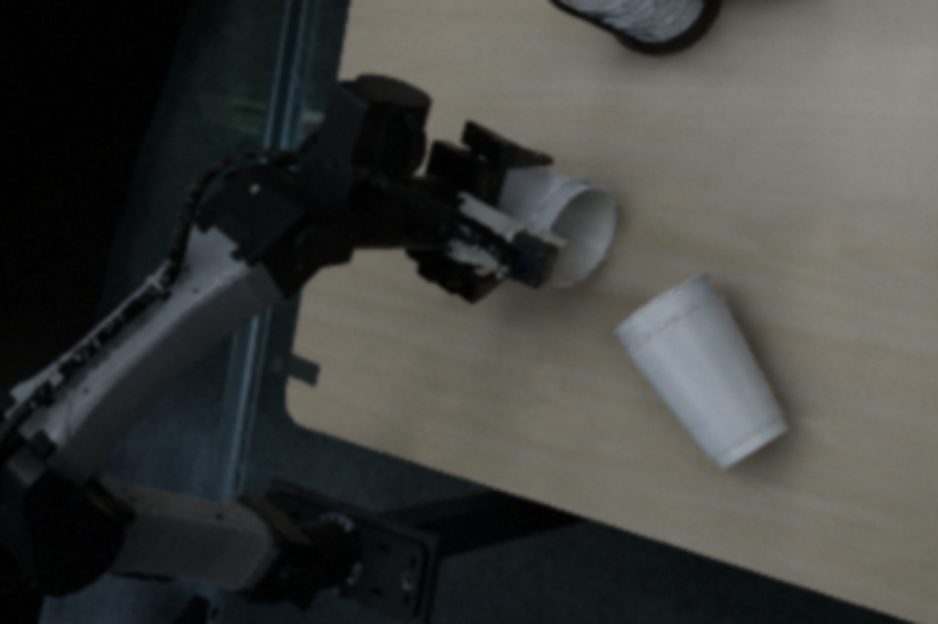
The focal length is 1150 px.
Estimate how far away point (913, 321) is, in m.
0.83
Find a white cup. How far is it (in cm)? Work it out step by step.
Location: (700, 362)
Edge pixels: (671, 320), (750, 451)
Size in pixels = sqrt((750 - 671)**2 + (451 - 320)**2) = 153 px
True size ~ 11.0 cm
Depth = focal length * true size / size in pixels = 1150 * 11.0 / 153 = 82.7 cm
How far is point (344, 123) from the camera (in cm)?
79.5
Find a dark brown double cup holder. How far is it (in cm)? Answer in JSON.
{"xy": [700, 27], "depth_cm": 93.0}
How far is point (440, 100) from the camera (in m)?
1.08
